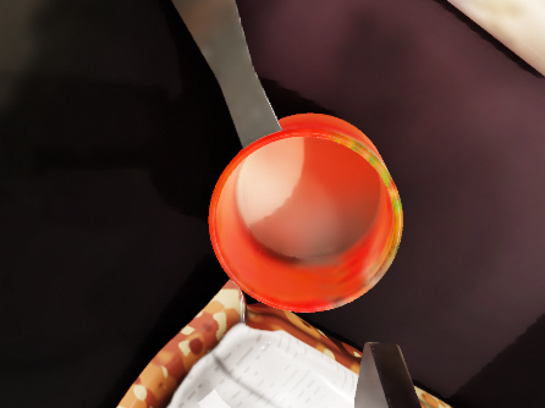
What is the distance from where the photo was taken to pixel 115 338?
0.281m

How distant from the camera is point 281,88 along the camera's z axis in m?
0.237

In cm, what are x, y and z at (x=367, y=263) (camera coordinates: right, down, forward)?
(2.9, 1.9, 22.2)

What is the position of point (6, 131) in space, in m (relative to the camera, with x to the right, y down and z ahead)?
(-0.092, -0.025, 0.235)

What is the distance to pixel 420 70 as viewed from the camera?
0.239m

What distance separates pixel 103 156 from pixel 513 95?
14.1 cm

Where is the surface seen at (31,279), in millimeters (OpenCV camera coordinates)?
(-96, 30, 264)

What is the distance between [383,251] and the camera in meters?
0.213

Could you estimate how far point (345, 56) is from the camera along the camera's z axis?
9.23 inches

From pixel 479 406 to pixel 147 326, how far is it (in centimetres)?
15.5

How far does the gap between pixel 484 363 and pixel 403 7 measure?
15.7 centimetres

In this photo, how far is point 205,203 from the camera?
25.5 centimetres

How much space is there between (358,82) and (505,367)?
0.147 m

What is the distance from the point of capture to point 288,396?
259 millimetres

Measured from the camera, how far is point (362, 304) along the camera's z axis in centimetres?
28.3

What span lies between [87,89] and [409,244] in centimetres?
13.2

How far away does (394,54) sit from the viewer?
0.236 m
